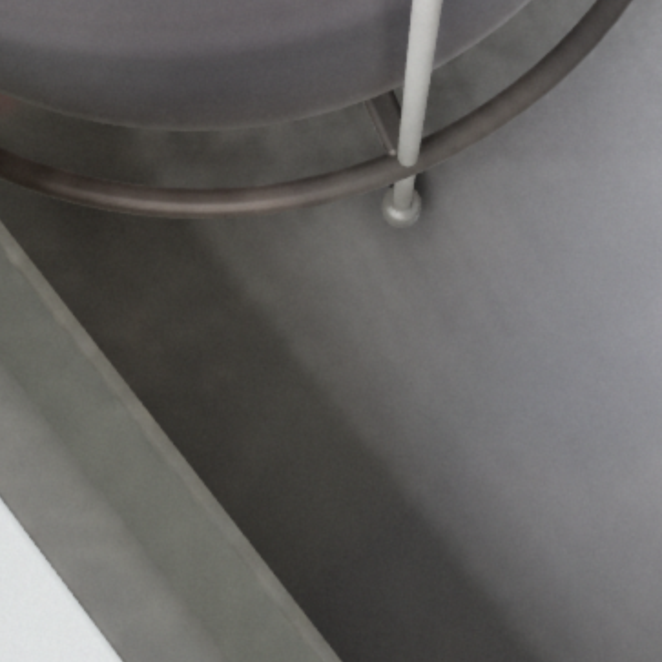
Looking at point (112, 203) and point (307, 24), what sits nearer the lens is point (307, 24).
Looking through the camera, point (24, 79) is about 29.0 centimeters away.
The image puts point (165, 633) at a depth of 28.9 centimeters.
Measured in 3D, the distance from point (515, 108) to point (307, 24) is 9.7 centimeters.
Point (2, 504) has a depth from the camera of 24.3 centimeters.
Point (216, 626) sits 34.1 centimeters from the camera.
